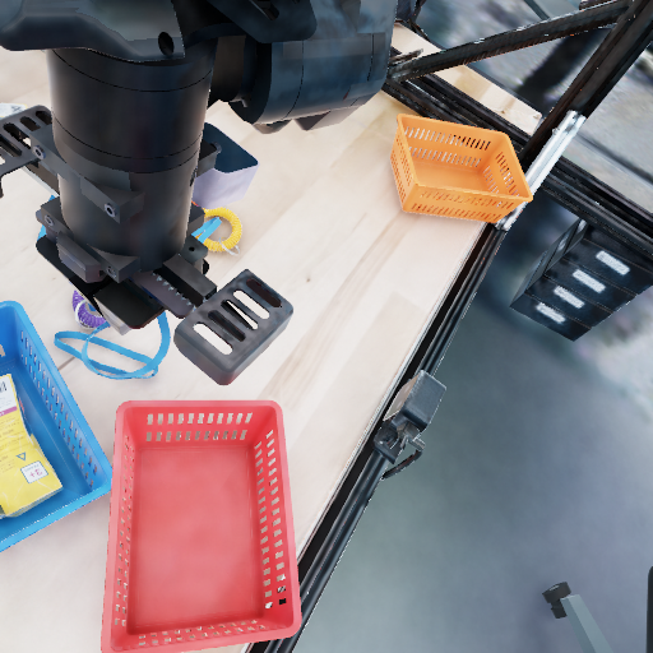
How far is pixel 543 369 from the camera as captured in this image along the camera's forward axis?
5.545ft

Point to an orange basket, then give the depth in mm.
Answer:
[443,189], 582 mm

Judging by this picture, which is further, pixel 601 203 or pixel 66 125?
pixel 601 203

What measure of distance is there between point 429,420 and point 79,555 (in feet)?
0.88

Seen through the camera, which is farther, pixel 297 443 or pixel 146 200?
pixel 297 443

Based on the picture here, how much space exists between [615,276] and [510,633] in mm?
928

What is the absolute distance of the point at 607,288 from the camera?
2.466ft

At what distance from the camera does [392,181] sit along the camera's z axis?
65.0cm

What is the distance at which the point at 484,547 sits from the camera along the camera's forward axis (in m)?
1.33

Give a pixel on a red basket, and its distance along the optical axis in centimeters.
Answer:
[170, 561], 37.5 centimeters

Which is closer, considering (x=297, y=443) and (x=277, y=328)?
(x=277, y=328)

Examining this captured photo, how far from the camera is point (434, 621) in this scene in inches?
47.70

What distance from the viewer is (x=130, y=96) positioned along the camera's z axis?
0.18 meters

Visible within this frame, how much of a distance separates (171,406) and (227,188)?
0.17 metres

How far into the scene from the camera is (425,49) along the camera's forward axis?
83.1 centimetres

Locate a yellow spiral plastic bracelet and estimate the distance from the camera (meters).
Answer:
(220, 211), 0.537 meters

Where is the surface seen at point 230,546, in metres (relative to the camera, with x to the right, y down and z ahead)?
(-0.069, 0.158, 0.391)

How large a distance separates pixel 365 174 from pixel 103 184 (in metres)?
0.47

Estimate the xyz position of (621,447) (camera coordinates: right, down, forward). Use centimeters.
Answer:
(88.1, 36.0, 162.3)

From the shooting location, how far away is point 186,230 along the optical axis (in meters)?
0.27
